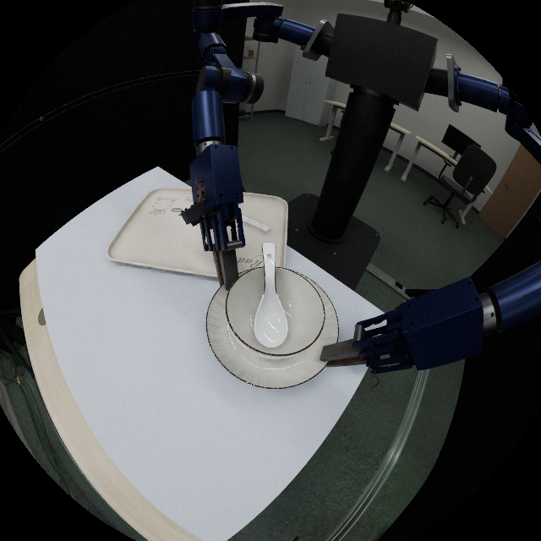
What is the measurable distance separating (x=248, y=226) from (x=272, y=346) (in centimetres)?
27.4

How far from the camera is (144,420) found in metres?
0.199

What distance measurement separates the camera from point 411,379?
0.874m

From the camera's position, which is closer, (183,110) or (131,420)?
(131,420)

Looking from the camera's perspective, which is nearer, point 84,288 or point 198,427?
point 198,427

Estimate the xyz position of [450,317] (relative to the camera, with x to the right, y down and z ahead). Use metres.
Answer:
(0.152, 0.039, 0.125)

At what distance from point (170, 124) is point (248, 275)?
66.65 inches

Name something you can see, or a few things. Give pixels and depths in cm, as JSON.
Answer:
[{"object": "white ceramic spoon", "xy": [275, 334], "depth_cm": 26.2}]

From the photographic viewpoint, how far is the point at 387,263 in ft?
4.538

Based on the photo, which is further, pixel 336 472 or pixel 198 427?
pixel 336 472

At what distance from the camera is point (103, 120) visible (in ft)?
2.629

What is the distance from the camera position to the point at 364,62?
32.5cm

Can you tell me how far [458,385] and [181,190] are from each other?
5.956ft

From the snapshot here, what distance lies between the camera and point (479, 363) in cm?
76.4

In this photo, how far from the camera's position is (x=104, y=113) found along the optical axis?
30.35 inches

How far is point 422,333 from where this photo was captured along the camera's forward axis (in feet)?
0.482

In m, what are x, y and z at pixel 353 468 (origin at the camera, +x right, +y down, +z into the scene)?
(0.384, 0.915, 0.592)

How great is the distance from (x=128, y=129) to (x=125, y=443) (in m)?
1.724
